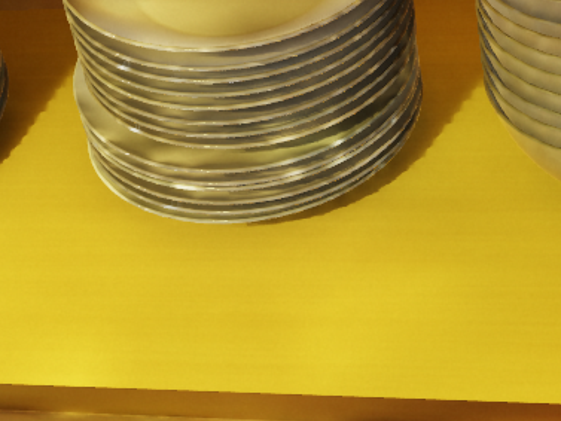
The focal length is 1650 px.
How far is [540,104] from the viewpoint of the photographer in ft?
2.729

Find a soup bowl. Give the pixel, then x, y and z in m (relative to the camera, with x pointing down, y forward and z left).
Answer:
(526, 70), at (-0.069, 0.820, -0.122)

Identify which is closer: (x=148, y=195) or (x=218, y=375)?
(x=218, y=375)

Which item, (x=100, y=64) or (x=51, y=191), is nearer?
(x=100, y=64)

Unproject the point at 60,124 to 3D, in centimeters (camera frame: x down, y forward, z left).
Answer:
(-5.3, 101.8, 13.6)

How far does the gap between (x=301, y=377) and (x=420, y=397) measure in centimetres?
6.2

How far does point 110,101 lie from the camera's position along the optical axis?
88.7 cm

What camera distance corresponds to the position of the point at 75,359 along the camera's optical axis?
2.823ft

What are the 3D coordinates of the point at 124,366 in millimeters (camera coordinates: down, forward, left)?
(81, 851, 81)

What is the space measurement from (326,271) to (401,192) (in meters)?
0.071

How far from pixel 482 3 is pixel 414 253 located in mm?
139

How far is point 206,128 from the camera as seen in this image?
0.866 m

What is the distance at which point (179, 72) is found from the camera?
0.849 metres

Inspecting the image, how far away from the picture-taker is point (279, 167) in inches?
34.75

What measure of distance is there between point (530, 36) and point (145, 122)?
0.207 meters

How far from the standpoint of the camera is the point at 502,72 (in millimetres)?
840

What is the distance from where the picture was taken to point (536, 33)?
0.797 metres
